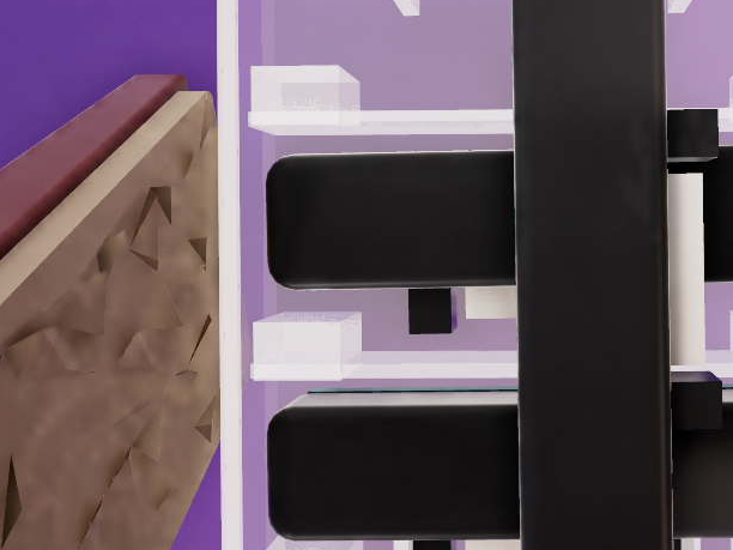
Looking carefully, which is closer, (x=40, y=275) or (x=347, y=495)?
(x=40, y=275)

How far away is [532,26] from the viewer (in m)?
0.060

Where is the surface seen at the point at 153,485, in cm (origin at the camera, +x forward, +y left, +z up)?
(5.9, 1.2, -1.2)

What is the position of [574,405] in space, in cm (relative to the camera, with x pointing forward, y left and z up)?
(6.0, -1.3, -0.8)

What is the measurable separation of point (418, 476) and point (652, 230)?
0.078ft

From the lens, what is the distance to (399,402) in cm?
7.1

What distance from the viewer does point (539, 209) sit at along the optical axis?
0.197 ft

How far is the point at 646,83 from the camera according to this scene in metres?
0.059

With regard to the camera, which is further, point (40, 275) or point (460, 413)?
point (460, 413)

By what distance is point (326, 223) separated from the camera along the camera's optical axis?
2.74 inches

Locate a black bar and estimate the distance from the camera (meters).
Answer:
(594,326), 0.060 meters

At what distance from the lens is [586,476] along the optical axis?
0.060 m

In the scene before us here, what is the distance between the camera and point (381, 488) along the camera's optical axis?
70mm

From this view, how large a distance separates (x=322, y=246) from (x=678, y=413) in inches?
1.04

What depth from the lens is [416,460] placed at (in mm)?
69

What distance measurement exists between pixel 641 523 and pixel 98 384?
0.106 ft
